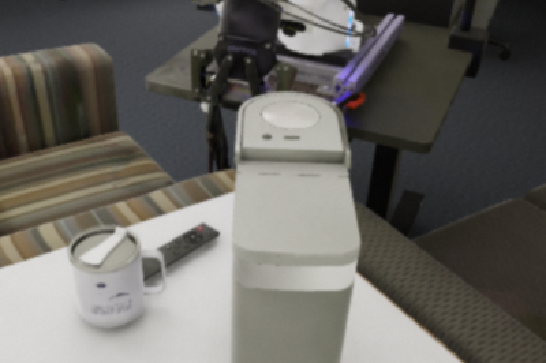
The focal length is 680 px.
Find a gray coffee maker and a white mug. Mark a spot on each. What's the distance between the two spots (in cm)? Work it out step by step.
Gray coffee maker: pixel (292, 197), depth: about 61.6 cm
White mug: pixel (108, 298), depth: about 85.1 cm
Offset across the image: about 24.4 cm
Depth offset = 85.1 - 61.6 = 23.5 cm
Straight-line distance = sqrt(offset across the image^2 + depth offset^2) = sqrt(24.4^2 + 23.5^2) = 33.9 cm
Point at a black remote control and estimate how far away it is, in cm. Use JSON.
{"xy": [204, 236], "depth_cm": 102.5}
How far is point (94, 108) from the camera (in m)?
1.77
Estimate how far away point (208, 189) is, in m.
1.25
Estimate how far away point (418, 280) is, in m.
1.07
